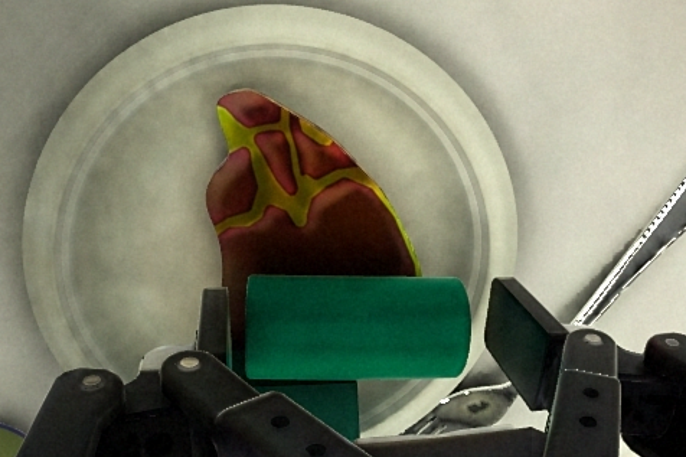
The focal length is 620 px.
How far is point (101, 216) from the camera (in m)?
0.18
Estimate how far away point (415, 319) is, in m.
0.16
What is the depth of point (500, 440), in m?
0.10
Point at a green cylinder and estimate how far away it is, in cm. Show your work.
Location: (422, 314)
Endpoints: (245, 326), (470, 329)
Apparent size = √((470 - 245)² + (329 - 326)²) = 225 px
Actual size ≈ 6.0 cm
Depth = focal length × actual size / apparent size = 620 × 6.0 / 225 = 16.5 cm
